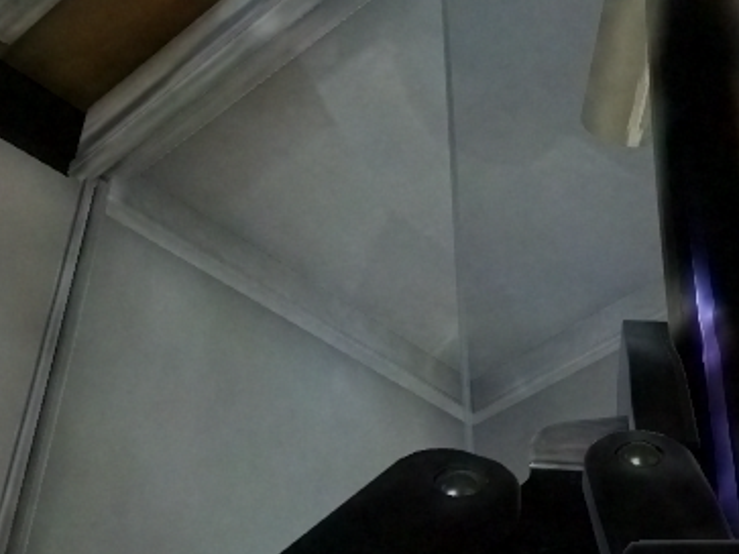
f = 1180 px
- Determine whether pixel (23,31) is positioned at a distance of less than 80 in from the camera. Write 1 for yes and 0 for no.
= 1
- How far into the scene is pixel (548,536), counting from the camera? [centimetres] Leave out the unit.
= 11.8
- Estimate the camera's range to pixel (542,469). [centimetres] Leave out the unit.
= 13.0
